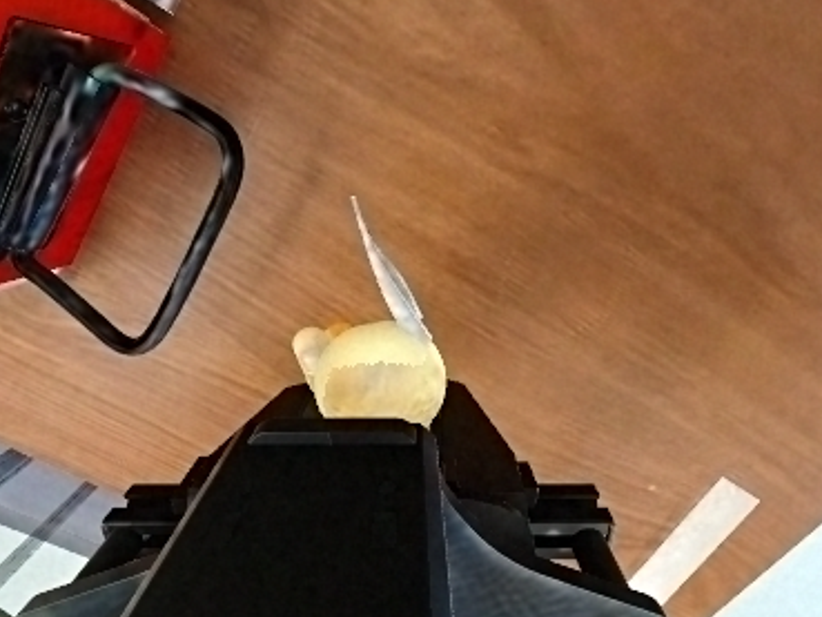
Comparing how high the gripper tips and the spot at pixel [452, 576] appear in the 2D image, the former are higher.
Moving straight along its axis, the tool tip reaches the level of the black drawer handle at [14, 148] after 31 millimetres.
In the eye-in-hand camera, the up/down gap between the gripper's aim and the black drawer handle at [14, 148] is 75 millimetres up.
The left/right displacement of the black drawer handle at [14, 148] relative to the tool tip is 115 millimetres to the left.
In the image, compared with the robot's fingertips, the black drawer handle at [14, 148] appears higher.
